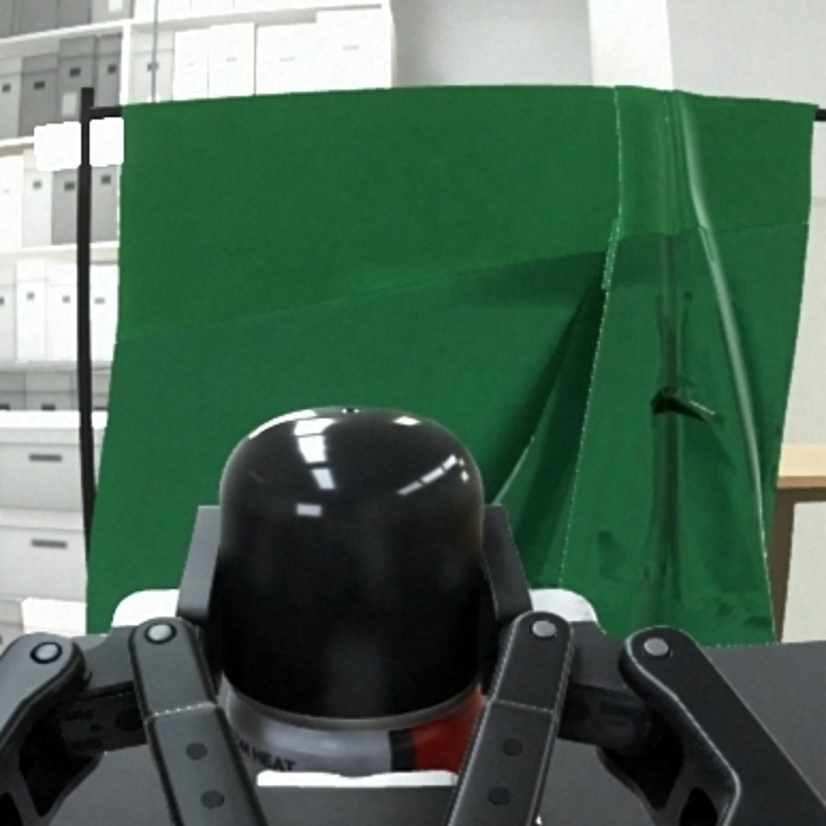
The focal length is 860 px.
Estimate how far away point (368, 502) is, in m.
0.142
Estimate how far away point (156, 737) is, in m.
0.113
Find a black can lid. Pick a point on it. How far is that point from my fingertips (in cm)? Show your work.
Where the fingertips would meet: pixel (350, 537), depth ≈ 18.7 cm
Black can lid: pixel (348, 626), depth ≈ 14.3 cm
Forward = object depth − fingertip depth = 14.3 − 18.7 = -4.4 cm
Right of the fingertips ≈ 0.0 cm
Down from the fingertips ≈ 0.8 cm
Distance = √(forward² + right² + down²) = √((-4.4)² + 0.0² + 0.8²) = 4.5 cm
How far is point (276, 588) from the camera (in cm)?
14.6
